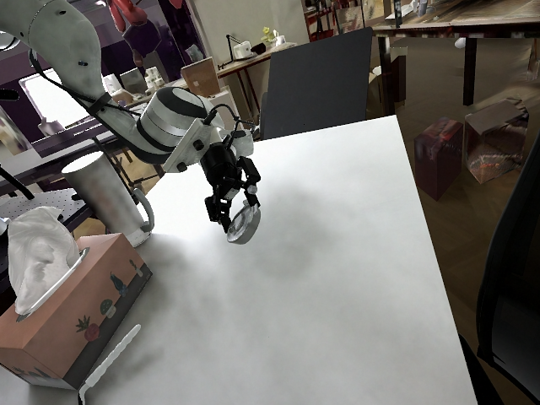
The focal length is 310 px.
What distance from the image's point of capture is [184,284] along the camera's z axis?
603 mm

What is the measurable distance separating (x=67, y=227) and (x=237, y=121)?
0.57 m

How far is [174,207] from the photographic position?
0.88 meters

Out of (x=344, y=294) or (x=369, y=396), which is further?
(x=344, y=294)

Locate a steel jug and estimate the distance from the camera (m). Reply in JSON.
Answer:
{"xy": [99, 177], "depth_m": 0.667}

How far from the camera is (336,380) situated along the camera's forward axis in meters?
0.38

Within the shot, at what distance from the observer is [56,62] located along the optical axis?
1.848 feet

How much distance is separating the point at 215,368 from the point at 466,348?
1.620 ft

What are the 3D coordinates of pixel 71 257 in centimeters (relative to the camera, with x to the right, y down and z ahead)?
(-35.7, 9.9, 54.8)

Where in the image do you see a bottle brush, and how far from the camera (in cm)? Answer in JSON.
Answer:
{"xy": [125, 341], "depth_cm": 47.3}

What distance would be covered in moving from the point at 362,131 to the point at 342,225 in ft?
1.41

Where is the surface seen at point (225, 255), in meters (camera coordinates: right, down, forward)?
(-0.093, 0.110, 0.639)

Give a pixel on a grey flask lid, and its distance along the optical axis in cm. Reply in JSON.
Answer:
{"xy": [251, 218], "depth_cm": 52.5}

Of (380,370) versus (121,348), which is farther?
(121,348)

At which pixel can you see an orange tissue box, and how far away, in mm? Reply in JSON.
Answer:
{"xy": [50, 351], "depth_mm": 447}

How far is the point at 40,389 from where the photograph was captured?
501mm

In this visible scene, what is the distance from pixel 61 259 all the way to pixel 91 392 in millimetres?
229

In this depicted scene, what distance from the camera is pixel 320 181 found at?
0.76 m

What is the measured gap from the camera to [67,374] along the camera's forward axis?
0.47 metres

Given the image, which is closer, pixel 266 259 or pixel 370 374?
pixel 370 374

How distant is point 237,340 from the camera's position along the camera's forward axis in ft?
1.53
